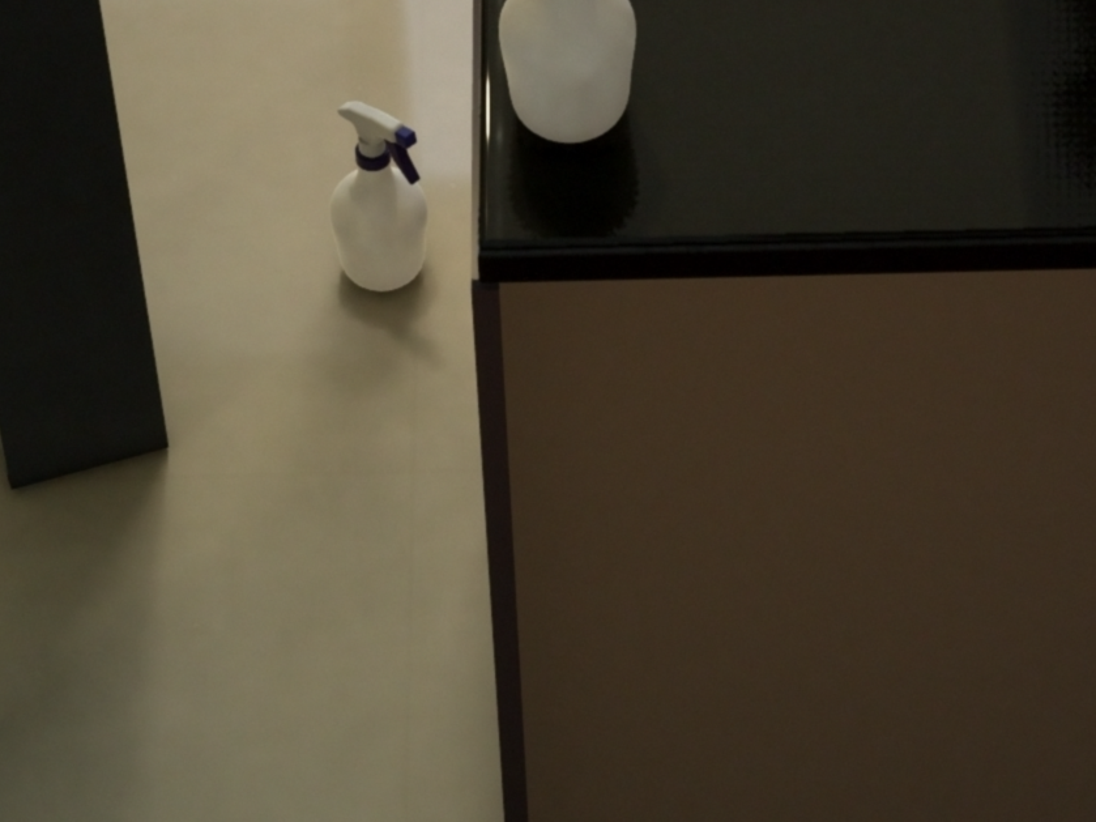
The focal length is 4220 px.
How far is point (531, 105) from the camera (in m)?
2.70
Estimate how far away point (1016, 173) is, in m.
2.71
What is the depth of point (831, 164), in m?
2.72
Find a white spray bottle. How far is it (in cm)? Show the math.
Pixel: (555, 30)
Edge pixels: (501, 50), (633, 50)
Apparent size = 633 − 501 = 132 px
Actual size ≈ 8.3 cm
Distance from the camera = focal length × actual size ÷ apparent size = 4220 × 8.3 ÷ 132 = 265.3 cm
